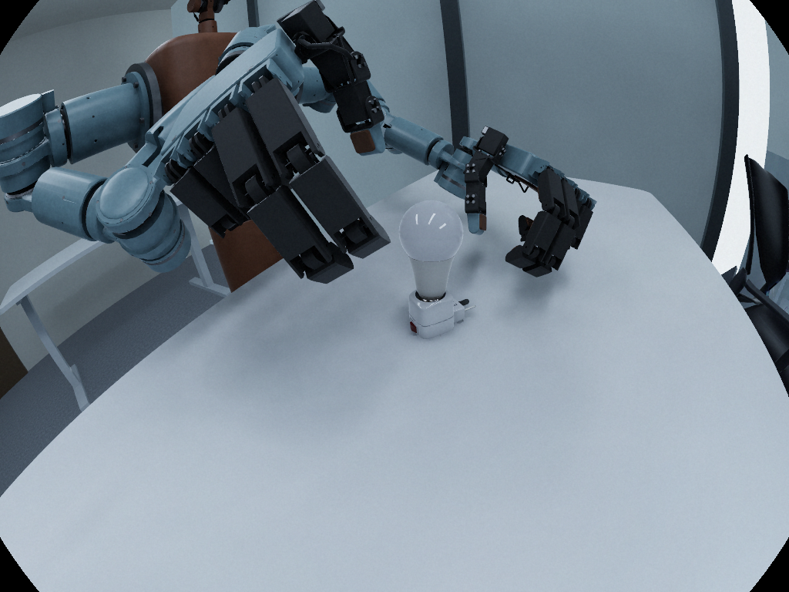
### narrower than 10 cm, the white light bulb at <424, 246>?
yes

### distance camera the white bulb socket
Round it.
33 cm

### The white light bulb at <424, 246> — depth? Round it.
27 cm

